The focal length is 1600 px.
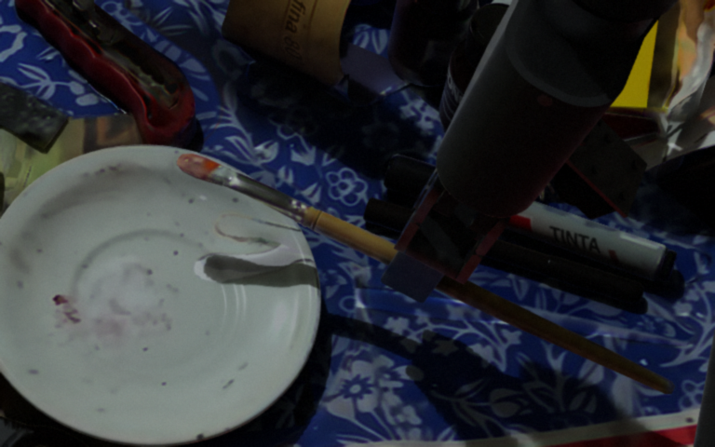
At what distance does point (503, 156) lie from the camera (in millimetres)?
550

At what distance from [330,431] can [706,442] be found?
1.034 ft

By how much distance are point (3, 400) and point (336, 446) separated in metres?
0.148

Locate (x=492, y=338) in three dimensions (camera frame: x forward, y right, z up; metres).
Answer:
(0.746, 0.063, -0.054)

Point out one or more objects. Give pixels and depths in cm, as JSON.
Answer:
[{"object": "paintbrush", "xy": [371, 249], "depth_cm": 70.5}, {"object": "thin black marker", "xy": [602, 280], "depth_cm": 75.6}, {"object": "red utility knife", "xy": [113, 52], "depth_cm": 78.7}, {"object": "thick white marker", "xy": [649, 264], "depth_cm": 75.8}, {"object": "tan cylinder", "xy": [277, 31], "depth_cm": 75.9}, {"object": "slim black cylinder", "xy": [376, 209], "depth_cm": 76.4}]

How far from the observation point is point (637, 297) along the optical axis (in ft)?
2.479

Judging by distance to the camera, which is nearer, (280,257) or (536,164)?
(536,164)

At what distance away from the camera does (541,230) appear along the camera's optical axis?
76.5 centimetres

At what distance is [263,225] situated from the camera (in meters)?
0.743

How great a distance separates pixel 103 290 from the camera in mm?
726

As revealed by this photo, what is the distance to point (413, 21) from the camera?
78.4cm

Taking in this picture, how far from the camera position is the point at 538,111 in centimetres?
52.3

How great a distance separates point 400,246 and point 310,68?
17.1cm

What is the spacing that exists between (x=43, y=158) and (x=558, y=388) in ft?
0.882

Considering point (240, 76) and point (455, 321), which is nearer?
point (455, 321)

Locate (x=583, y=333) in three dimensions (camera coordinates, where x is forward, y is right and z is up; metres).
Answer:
(0.752, 0.106, -0.052)

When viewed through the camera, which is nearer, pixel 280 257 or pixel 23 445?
pixel 23 445

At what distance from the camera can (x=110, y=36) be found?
79.0 cm
